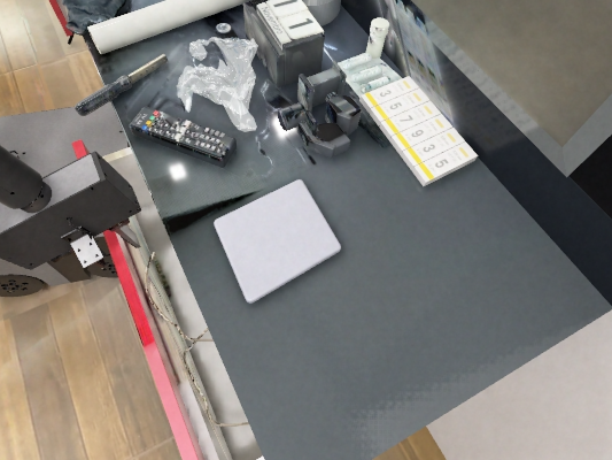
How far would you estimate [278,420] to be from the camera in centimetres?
44.5

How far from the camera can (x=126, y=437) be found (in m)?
1.245

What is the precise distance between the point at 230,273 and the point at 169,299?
0.313 metres

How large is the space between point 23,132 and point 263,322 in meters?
1.327

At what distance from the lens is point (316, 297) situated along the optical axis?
51.2cm

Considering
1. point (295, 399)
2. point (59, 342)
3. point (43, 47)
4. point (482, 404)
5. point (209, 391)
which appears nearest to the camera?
point (295, 399)

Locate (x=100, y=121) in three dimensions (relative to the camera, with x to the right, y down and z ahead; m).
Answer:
(-0.706, -0.373, 1.409)

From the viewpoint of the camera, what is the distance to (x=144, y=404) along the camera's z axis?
1.292 meters

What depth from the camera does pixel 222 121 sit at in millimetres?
635

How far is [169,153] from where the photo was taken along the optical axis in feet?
1.973

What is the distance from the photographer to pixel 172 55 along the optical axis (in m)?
0.697

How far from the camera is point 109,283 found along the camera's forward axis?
4.819 feet

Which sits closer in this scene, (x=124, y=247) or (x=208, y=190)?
(x=208, y=190)

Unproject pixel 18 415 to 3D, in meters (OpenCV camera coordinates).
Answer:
(-0.884, 0.571, 1.253)

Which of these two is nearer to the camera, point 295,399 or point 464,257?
point 295,399

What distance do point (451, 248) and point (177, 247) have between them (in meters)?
0.356

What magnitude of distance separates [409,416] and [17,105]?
2.113 metres
